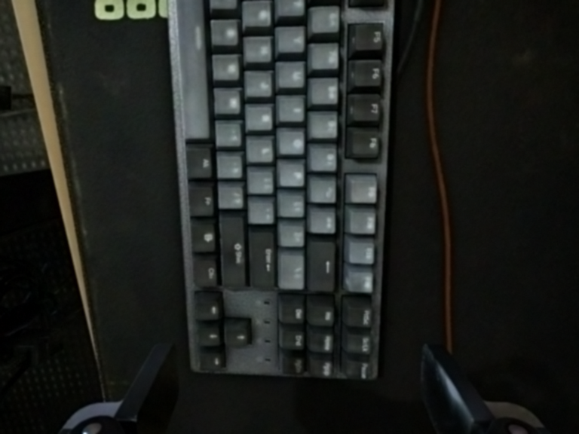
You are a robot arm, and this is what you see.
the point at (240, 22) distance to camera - 230 mm
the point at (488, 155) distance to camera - 266 mm
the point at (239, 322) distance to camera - 269 mm
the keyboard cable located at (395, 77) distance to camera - 252 mm
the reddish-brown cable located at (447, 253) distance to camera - 278 mm
